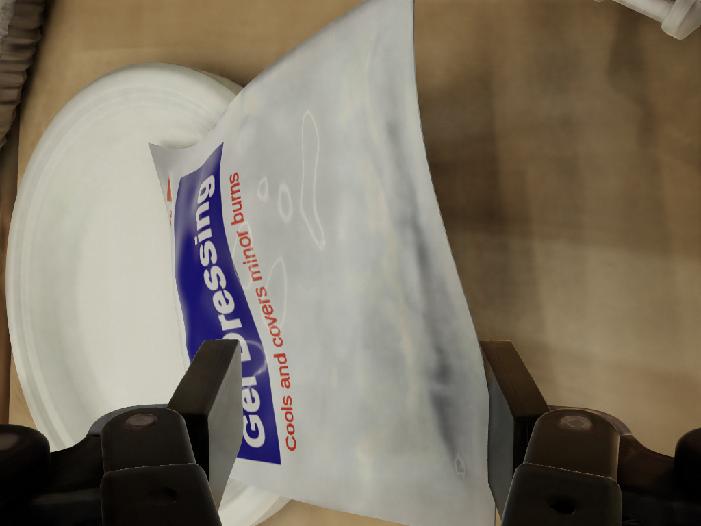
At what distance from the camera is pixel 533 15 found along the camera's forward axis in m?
0.192

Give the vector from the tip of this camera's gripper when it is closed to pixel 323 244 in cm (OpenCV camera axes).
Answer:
(-0.8, -2.9, 2.2)

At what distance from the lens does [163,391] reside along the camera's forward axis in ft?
0.864

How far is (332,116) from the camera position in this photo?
17.1 cm

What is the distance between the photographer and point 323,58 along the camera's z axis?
17.0 centimetres

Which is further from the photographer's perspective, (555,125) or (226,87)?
(226,87)

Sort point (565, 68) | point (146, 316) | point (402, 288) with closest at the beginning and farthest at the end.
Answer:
1. point (402, 288)
2. point (565, 68)
3. point (146, 316)

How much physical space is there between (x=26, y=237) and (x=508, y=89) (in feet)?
0.615

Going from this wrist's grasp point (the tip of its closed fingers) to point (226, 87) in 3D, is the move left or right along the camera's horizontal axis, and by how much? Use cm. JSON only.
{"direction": "left", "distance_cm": 3.7}

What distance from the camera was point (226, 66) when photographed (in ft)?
0.840

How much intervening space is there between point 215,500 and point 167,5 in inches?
7.83

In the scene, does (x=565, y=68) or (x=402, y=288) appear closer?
(x=402, y=288)

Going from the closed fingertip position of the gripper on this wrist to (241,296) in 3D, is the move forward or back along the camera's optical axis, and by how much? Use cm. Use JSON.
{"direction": "forward", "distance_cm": 4.4}

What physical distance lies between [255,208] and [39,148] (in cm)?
12.3

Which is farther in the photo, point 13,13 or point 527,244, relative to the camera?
point 13,13

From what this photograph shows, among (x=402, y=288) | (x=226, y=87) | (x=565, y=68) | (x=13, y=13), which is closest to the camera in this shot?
(x=402, y=288)

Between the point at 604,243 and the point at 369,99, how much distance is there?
69mm

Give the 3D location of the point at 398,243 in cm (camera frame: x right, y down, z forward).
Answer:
(1.0, -0.4, 15.9)

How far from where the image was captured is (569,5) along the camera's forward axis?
0.611 ft

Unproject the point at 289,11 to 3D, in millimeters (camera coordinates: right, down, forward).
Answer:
(-19, -78, 239)

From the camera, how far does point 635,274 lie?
18.0 centimetres

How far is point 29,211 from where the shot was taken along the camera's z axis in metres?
0.284

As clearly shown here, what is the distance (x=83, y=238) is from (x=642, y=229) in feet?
0.649

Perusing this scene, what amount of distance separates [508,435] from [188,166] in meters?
0.144

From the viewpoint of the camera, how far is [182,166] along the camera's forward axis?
0.781ft

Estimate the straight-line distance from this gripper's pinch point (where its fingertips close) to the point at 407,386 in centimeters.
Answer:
1.3

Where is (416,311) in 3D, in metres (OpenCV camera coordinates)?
(0.013, 0.010, 0.156)
